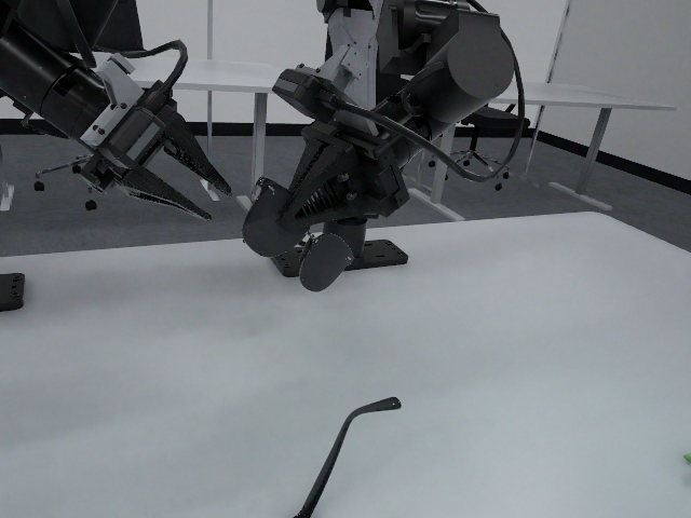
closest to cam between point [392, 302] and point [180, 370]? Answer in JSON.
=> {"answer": "point [180, 370]"}
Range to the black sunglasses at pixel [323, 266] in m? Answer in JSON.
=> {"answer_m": 0.502}
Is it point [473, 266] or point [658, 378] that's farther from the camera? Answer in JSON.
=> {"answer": "point [473, 266]"}
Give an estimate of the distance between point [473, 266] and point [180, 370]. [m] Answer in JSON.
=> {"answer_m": 0.477}
